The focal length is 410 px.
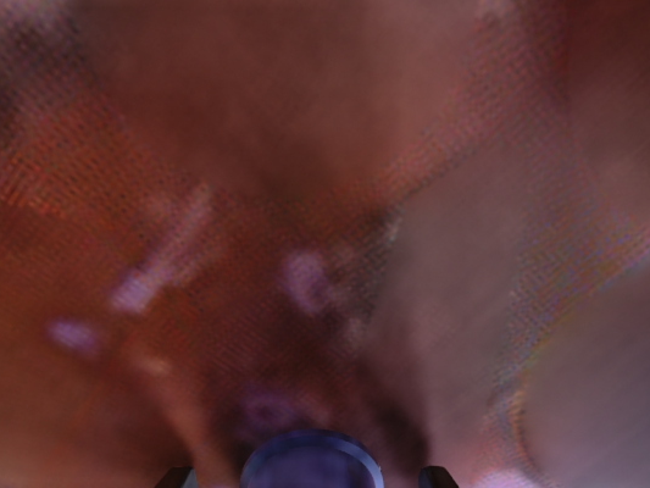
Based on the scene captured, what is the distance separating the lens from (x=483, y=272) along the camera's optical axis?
79 millimetres

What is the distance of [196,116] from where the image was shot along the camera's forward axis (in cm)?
6.7

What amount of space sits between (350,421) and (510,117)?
68 mm

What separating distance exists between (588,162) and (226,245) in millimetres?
66

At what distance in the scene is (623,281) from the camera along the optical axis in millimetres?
81

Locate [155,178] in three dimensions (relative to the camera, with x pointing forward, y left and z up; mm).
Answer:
(70, 29, 11)

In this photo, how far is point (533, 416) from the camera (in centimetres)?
9.1

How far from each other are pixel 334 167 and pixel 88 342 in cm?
5.9

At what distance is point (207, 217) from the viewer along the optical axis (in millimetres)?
73

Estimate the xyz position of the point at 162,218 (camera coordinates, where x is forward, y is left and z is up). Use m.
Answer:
(0.072, 0.029, 0.004)

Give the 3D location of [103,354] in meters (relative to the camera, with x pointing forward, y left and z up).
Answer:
(0.081, 0.044, -0.022)

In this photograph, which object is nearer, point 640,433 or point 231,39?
point 231,39

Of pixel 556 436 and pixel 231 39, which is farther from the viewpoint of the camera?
pixel 556 436

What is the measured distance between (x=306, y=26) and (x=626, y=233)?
0.07m

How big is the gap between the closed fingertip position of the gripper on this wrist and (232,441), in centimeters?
1.9

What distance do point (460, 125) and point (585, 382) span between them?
0.06 metres

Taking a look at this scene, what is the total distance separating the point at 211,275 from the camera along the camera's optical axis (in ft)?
0.25

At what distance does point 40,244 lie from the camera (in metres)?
0.07

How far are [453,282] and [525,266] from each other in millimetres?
14

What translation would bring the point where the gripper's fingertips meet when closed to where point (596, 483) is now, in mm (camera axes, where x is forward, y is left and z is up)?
(8, -69, -4)

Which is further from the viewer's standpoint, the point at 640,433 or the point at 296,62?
the point at 640,433

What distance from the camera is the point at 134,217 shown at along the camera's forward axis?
7.2 centimetres

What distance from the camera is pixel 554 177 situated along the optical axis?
7.3 centimetres

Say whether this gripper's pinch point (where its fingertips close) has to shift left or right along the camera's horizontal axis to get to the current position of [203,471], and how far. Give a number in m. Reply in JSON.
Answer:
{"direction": "left", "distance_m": 0.024}
